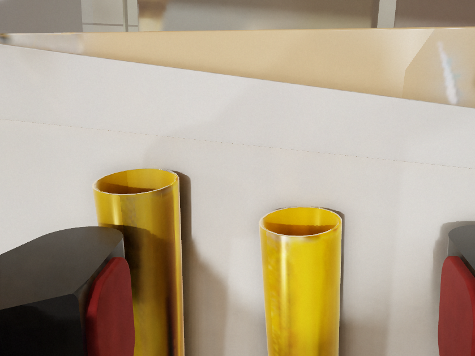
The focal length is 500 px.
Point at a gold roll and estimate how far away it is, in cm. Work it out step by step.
Pixel: (300, 236)
Edges: (263, 294), (340, 294)
Size in pixels = 340 − 263 = 77 px
Physical size ≈ 2.4 cm
Depth = focal length × physical size / size in pixels = 500 × 2.4 / 77 = 15.6 cm
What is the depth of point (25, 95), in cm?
18.8
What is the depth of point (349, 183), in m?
0.168
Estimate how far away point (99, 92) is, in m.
0.181
